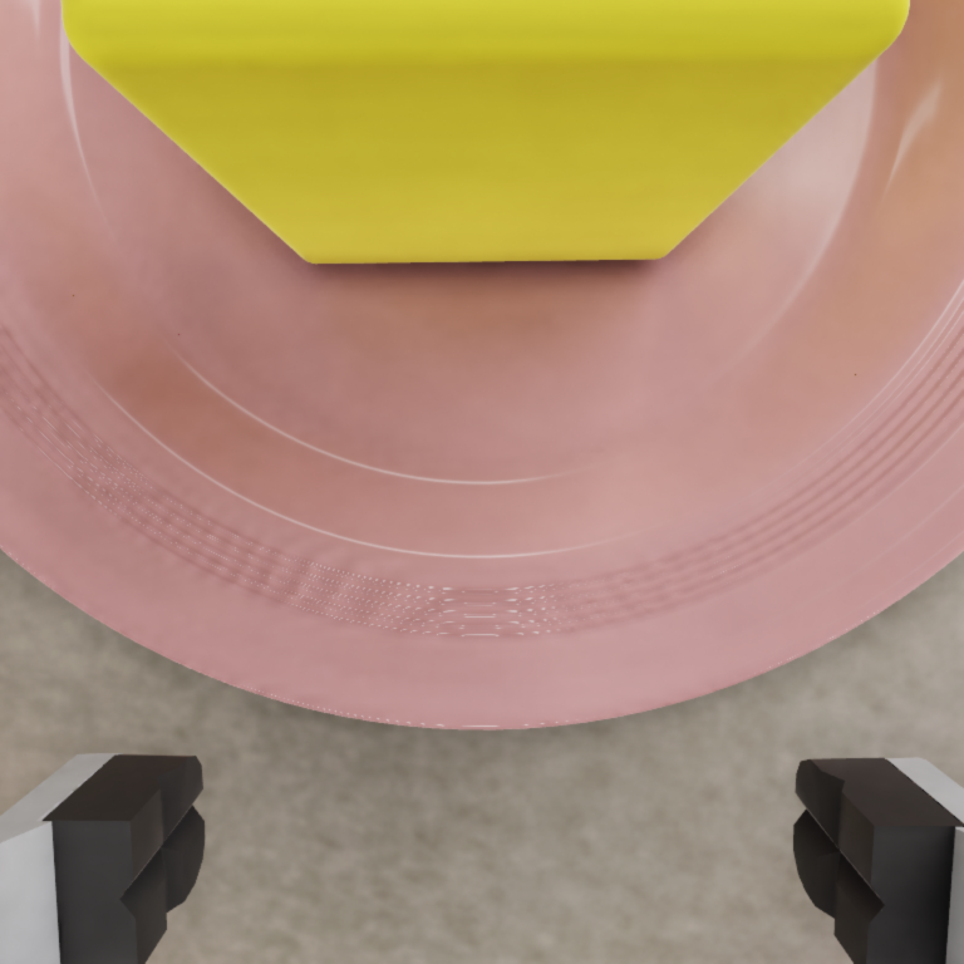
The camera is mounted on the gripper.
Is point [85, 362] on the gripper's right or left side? Left
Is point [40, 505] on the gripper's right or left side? Left
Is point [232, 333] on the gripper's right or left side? Left
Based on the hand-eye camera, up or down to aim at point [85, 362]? Up
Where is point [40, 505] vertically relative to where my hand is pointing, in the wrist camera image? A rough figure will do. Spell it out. Up four centimetres
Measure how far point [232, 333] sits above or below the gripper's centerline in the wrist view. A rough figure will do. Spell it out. Up seven centimetres
